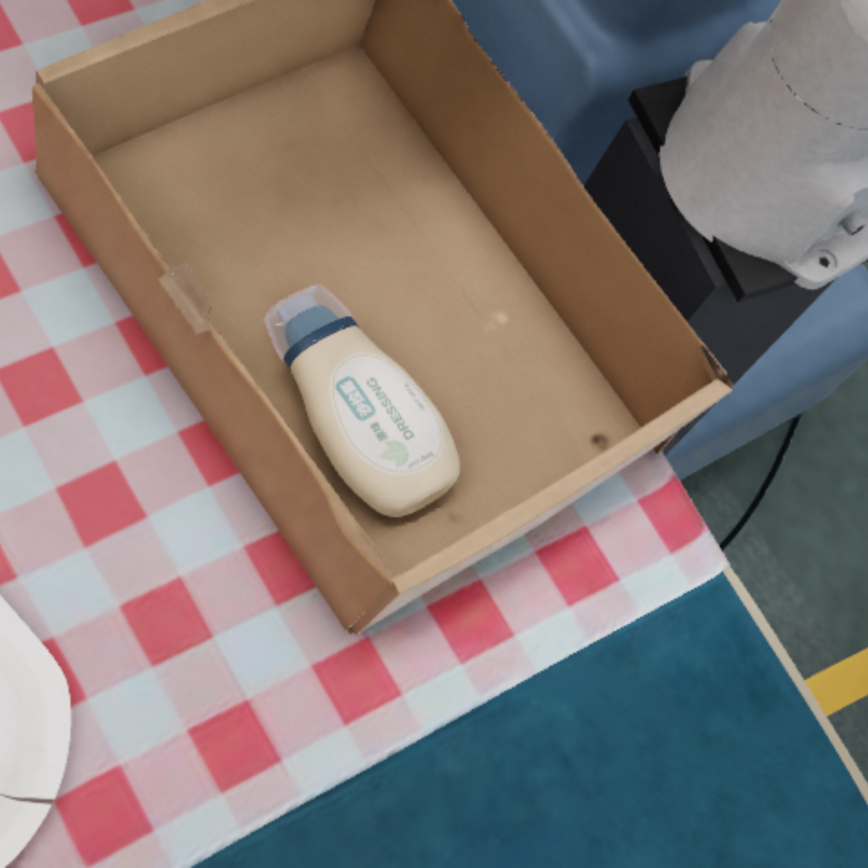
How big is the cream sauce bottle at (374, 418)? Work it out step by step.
Actual size ≈ 11.7 cm
Opposite edges: (326, 338), (426, 505)
Apparent size = √((426 − 326)² + (505 − 338)²) = 195 px
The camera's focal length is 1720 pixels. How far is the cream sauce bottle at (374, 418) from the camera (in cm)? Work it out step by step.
Distance = focal length × actual size / apparent size = 1720 × 11.7 / 195 = 103.2 cm
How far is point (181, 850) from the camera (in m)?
0.923
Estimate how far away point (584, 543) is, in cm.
106.2
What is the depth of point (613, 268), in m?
1.053
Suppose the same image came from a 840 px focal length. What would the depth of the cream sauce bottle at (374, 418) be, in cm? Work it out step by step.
Distance = focal length × actual size / apparent size = 840 × 11.7 / 195 = 50.4 cm
